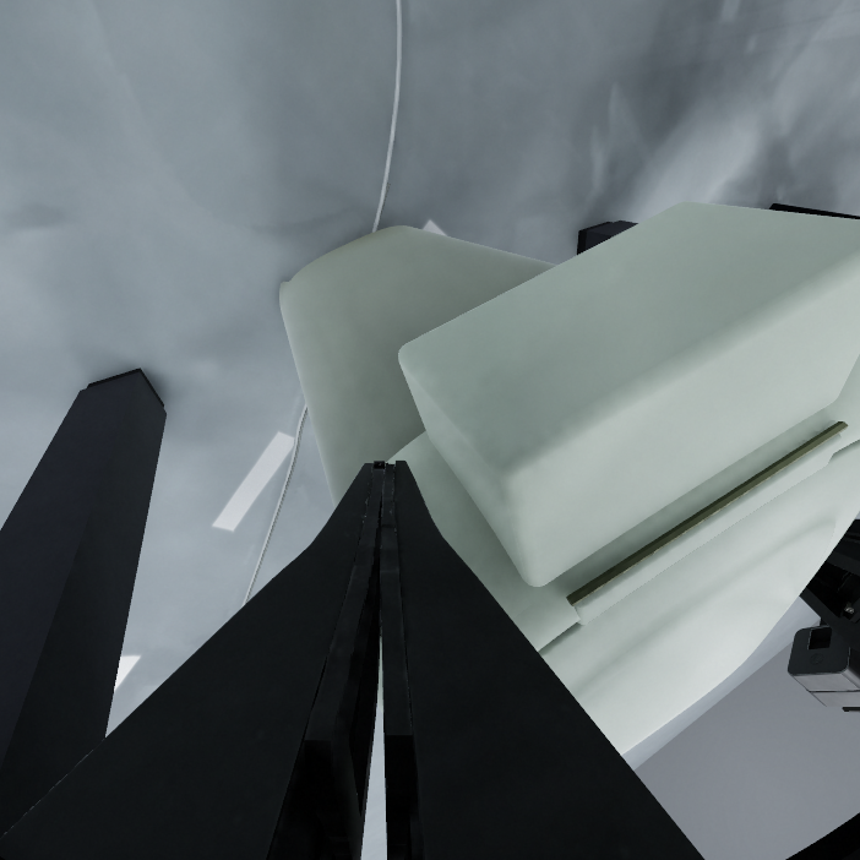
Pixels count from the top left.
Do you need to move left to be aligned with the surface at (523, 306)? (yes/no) no
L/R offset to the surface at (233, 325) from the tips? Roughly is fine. left 18 cm
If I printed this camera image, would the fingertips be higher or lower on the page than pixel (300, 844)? higher
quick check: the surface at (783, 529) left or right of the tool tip right
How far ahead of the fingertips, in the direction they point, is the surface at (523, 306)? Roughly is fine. 3 cm
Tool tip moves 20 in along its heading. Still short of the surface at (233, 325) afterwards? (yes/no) no
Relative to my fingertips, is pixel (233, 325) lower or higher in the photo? higher
